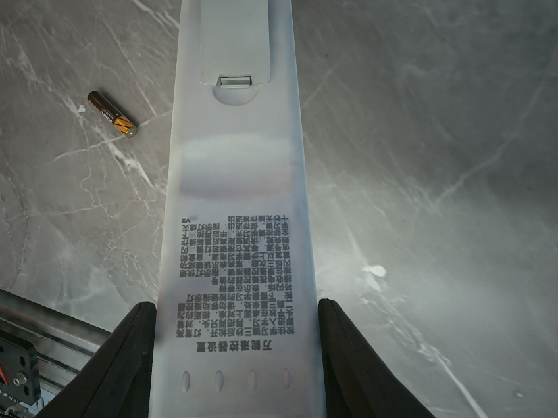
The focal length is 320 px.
- From this vantage point, how far off is the surface at (280,144), in mm? Leave out the unit.
= 108
- Can you tell how far the surface at (151,200) is from the camera, in mm? Leave out the unit.
= 243
- I want to know how far the surface at (287,125) is from the camera. (in mm) Leave out the unit.
= 110
- is the surface at (228,347) nearer to camera compared to the surface at (456,52)
(yes/no)
= yes
- If I drew a straight line from the surface at (495,61) to the surface at (287,125), how long would it be, in mm? Leave out the unit.
= 123
- From this vantage point, how far off is the surface at (495,61), in mm? Leave out the unit.
= 163
- Please verify whether the lens is less than 120 mm from the surface at (489,413). (yes/no)
= no
